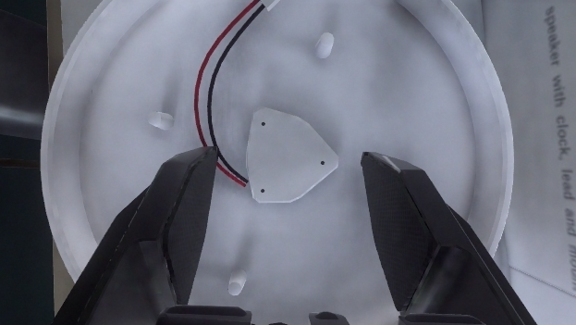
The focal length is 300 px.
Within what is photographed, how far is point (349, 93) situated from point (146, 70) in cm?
8.2

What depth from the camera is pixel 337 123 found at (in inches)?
4.83

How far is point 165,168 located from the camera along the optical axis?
7.5 cm

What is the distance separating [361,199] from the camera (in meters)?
0.124

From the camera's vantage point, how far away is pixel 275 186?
0.378ft

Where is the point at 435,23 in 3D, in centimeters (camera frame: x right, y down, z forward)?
(5.7, -5.3, 11.6)

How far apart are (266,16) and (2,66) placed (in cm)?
22.6

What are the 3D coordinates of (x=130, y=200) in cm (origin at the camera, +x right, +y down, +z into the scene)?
(-6.3, 1.5, 12.1)

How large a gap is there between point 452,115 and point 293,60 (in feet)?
0.225

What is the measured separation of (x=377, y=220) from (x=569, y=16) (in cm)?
13.9

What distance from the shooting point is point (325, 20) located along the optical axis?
0.122 m

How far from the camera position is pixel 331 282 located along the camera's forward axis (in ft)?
0.407

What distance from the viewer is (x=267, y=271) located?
0.123m

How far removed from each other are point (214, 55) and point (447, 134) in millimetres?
100

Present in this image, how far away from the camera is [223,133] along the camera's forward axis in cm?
12.1

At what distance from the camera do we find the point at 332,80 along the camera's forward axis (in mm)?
122

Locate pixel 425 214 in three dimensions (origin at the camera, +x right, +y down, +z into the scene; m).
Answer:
(0.030, 0.011, 0.066)

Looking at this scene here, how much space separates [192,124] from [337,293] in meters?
0.091
